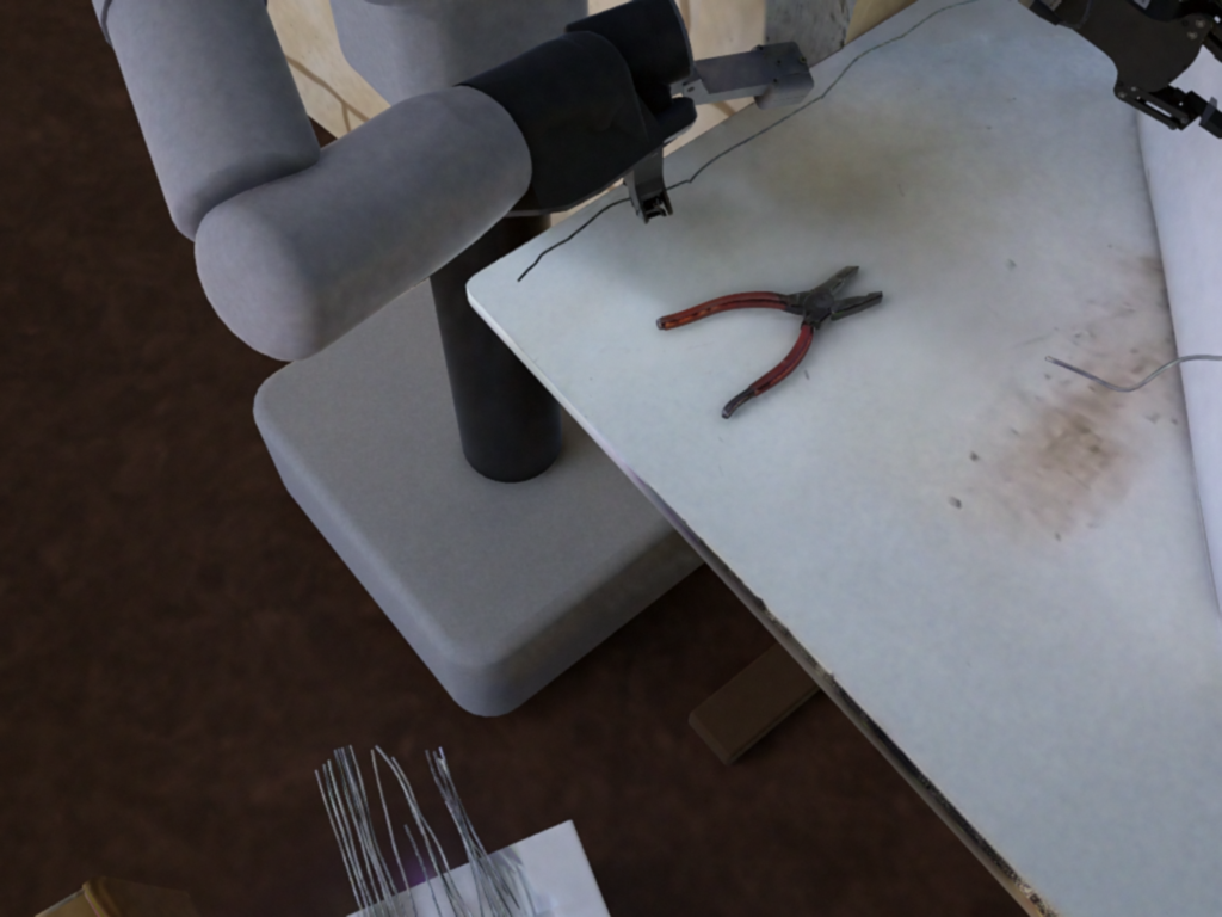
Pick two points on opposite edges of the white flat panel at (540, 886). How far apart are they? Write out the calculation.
True size ~ 9.9 cm
Opposite edges: (506, 901), (590, 867)
Size in pixels = sqrt((590 - 506)**2 + (901 - 867)**2) = 91 px
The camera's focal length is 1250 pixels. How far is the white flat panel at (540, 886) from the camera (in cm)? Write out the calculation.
Distance = focal length * true size / size in pixels = 1250 * 9.9 / 91 = 136.0 cm
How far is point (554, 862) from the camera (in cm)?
139.4
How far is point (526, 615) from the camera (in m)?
1.49
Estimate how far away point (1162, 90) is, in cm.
88.3
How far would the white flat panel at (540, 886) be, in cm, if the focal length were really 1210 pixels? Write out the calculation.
Distance = focal length * true size / size in pixels = 1210 * 9.9 / 91 = 131.6 cm
